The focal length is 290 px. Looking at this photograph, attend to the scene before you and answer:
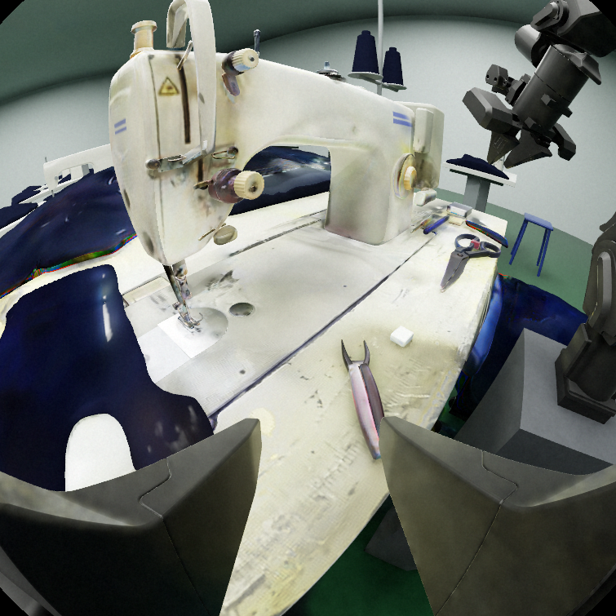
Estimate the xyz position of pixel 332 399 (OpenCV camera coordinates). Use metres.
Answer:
(0.017, 0.062, 0.189)

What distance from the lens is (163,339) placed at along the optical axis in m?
0.234

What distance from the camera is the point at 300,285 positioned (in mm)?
307

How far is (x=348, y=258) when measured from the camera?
1.192 feet

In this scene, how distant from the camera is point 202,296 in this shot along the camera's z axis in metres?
0.289

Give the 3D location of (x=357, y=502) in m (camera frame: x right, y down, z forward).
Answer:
(0.027, 0.106, 0.129)

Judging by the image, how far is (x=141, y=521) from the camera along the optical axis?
0.023 meters

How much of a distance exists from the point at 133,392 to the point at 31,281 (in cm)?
39.4

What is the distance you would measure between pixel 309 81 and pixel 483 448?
1.212 feet

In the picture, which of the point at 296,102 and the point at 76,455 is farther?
the point at 296,102

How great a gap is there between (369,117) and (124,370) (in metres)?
0.347

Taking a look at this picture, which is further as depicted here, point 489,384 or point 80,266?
point 489,384

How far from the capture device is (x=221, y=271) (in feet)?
1.095

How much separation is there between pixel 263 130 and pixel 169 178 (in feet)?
0.255

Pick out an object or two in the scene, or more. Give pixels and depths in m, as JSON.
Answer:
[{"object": "thread snips", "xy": [368, 418], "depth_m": 0.164}, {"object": "white sewing machine", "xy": [162, 158], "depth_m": 0.132}, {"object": "cream ribbed knob", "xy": [244, 182], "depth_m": 0.157}, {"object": "sewing machine slide plate", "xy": [170, 354], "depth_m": 0.219}]

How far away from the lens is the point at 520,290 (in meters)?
0.683

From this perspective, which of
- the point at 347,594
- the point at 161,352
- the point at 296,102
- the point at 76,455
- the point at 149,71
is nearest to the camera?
the point at 149,71

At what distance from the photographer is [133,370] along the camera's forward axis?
19.2 centimetres
